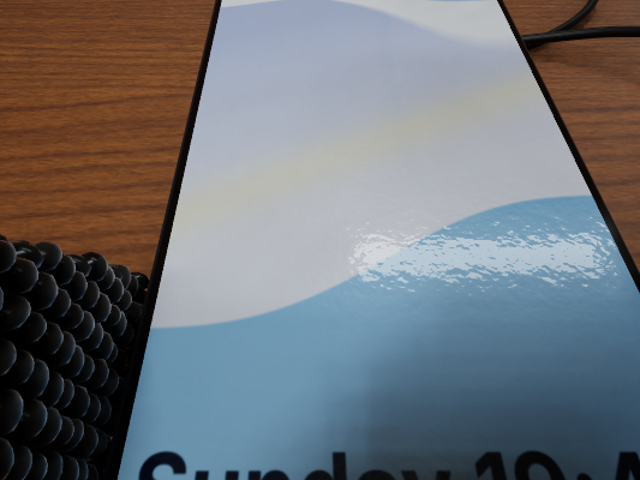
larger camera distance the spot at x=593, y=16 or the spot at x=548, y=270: the spot at x=593, y=16
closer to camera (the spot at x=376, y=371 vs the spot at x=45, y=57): the spot at x=376, y=371
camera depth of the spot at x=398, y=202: 10.1 cm
